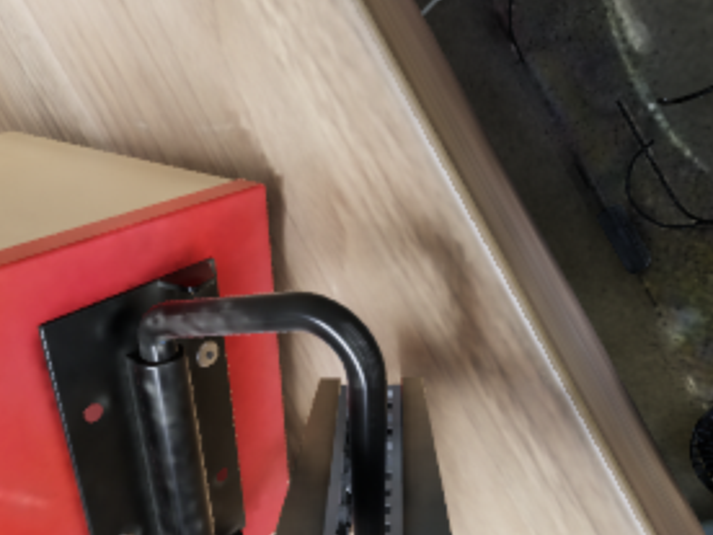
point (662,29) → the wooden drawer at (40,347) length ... 37.6 inches
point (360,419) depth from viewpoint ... 5.3 inches
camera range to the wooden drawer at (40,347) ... 5.7 inches
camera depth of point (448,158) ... 6.3 inches
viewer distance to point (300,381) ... 8.5 inches
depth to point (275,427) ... 8.3 inches
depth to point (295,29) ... 6.8 inches
